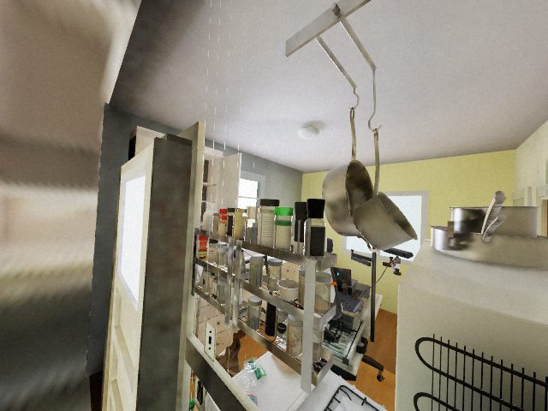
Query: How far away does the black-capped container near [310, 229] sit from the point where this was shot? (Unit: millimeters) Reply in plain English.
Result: The distance between the lens and the black-capped container near [310, 229] is 411 millimetres.
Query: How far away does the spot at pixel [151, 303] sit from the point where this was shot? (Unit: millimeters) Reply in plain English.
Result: The distance between the lens and the spot at pixel [151, 303] is 741 millimetres.
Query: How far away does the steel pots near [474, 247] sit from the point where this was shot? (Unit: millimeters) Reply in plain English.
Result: The distance between the lens and the steel pots near [474, 247] is 505 millimetres.
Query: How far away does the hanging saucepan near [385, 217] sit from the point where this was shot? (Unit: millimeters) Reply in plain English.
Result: The distance between the lens and the hanging saucepan near [385, 217] is 454 millimetres.
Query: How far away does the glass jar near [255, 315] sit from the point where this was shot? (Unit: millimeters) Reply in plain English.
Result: The distance between the lens and the glass jar near [255, 315] is 538 millimetres.
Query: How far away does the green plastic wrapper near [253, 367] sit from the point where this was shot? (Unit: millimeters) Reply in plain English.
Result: The distance between the lens and the green plastic wrapper near [253, 367] is 903 millimetres.
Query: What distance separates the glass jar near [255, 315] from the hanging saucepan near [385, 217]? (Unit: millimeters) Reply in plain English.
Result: The 3D distance between the glass jar near [255, 315] and the hanging saucepan near [385, 217] comes to 458 millimetres.
